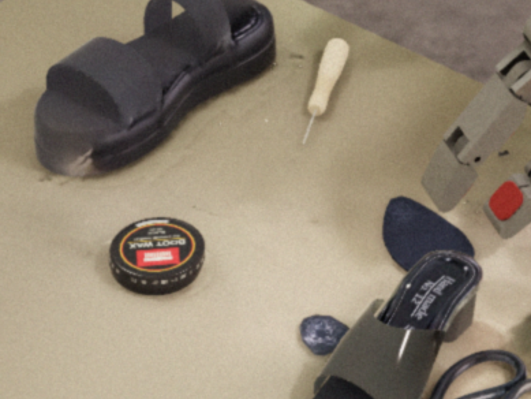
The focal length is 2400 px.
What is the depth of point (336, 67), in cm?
227.6
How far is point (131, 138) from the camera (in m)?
2.163
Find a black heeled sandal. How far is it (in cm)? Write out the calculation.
Position in the image: (442, 310)
Endpoints: (348, 330), (427, 381)
Apparent span = √((427 - 348)² + (381 - 330)²) = 94 px
Physical span ≈ 7.5 cm
Distance = focal length · physical span / apparent span = 2400 · 7.5 / 94 = 191.5 cm
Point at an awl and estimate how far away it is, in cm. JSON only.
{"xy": [335, 56], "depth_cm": 228.3}
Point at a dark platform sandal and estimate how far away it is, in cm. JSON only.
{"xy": [119, 116], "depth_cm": 215.4}
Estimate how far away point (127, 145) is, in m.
2.165
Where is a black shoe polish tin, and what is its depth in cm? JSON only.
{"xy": [189, 282], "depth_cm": 205.5}
